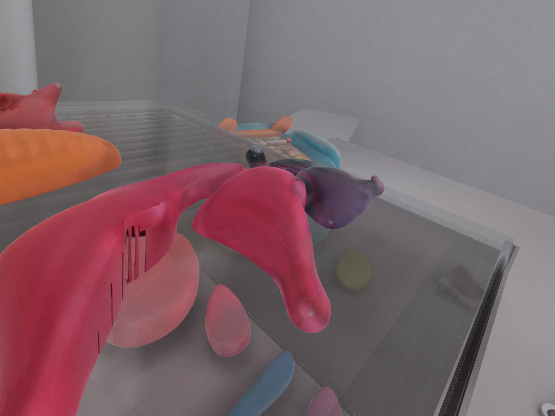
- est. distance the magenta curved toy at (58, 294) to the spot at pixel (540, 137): 151.4 centimeters.
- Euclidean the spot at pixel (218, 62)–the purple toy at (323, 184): 154.5 centimeters.
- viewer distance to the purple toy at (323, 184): 11.4 centimeters.
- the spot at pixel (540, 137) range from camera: 114.0 centimeters.
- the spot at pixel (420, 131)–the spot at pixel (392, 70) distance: 28.4 centimeters.
